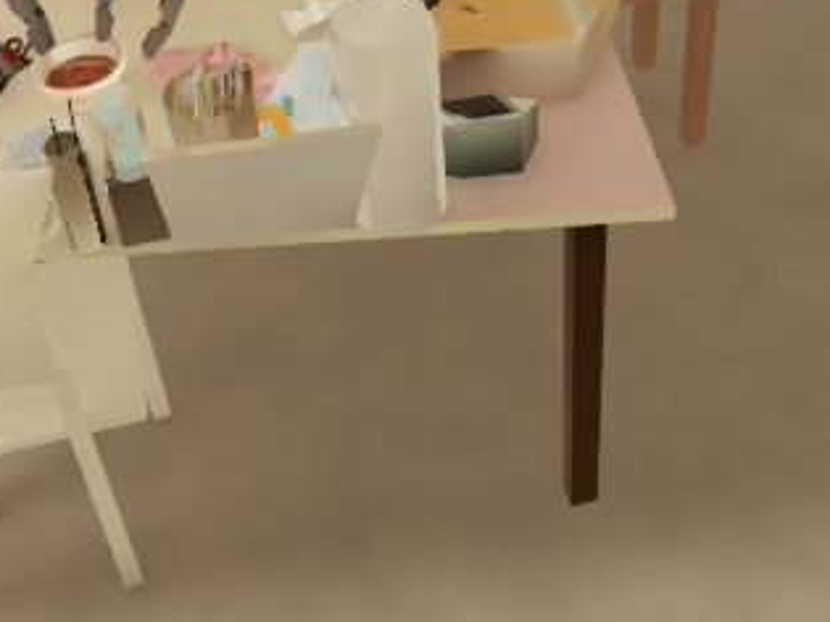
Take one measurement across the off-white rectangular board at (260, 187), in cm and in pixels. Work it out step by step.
Physical span ≈ 26.8 cm
Edge pixels: (158, 200), (368, 174)
Span in pixels = sqrt((368 - 158)^2 + (200 - 174)^2) = 212 px
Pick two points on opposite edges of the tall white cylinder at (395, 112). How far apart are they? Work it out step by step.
Physical span ≈ 13.2 cm
Edge pixels: (337, 116), (439, 109)
Span in pixels = sqrt((439 - 337)^2 + (116 - 109)^2) = 102 px
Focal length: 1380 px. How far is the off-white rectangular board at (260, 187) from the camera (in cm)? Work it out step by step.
Depth = focal length * physical span / span in pixels = 1380 * 26.8 / 212 = 174.5 cm
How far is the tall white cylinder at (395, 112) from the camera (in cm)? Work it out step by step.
Depth = focal length * physical span / span in pixels = 1380 * 13.2 / 102 = 178.6 cm
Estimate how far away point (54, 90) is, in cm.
211.1
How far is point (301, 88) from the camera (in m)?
2.059
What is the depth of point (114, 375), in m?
2.156
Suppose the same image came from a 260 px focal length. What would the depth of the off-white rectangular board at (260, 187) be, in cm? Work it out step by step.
Depth = focal length * physical span / span in pixels = 260 * 26.8 / 212 = 32.9 cm
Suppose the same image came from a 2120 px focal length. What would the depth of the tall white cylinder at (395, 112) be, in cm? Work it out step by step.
Depth = focal length * physical span / span in pixels = 2120 * 13.2 / 102 = 274.4 cm
